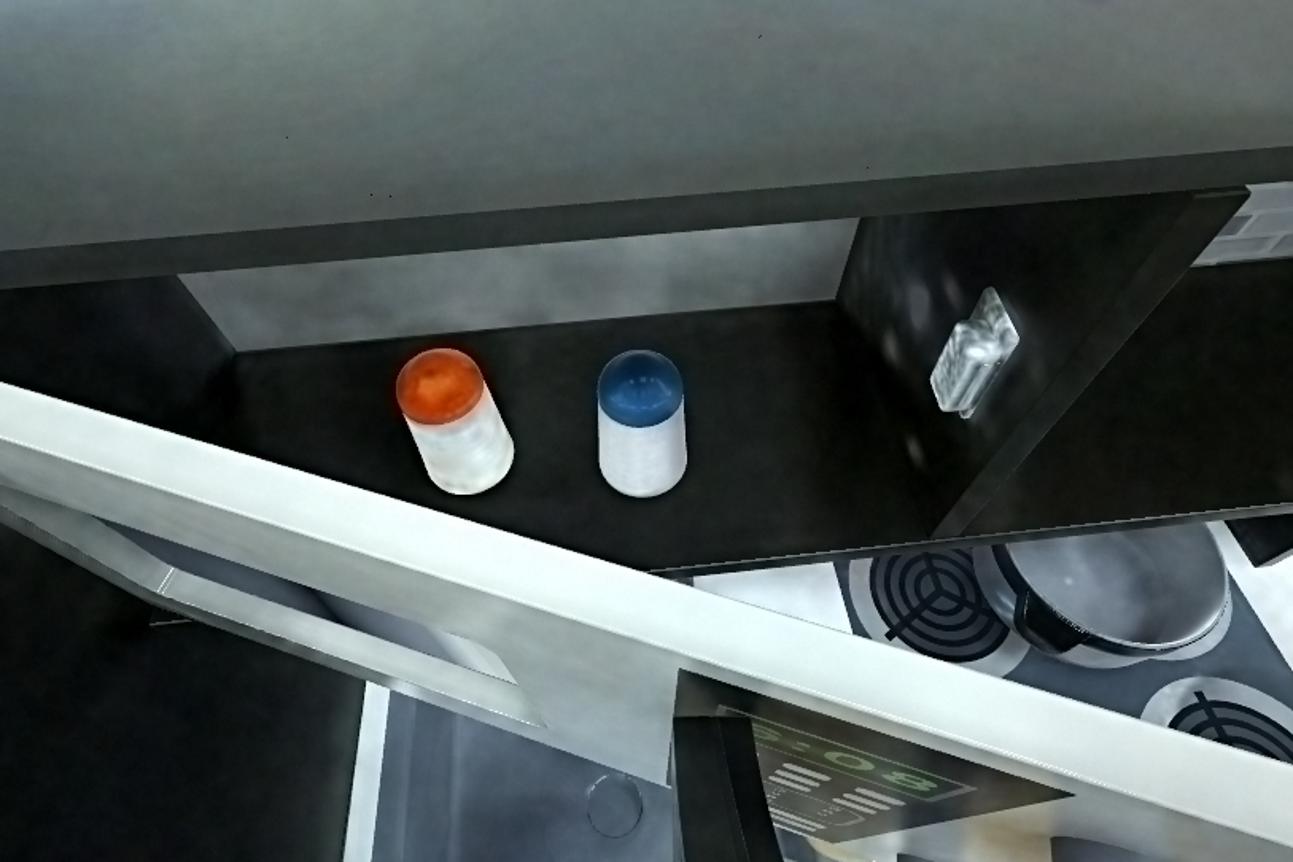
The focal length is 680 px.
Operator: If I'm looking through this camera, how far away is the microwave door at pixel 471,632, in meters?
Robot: about 0.111 m
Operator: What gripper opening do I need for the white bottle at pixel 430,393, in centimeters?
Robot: about 3.0 cm
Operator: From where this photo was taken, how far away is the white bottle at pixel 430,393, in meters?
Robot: about 0.219 m
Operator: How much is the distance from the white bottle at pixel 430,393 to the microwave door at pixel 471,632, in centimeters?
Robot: about 12.3 cm
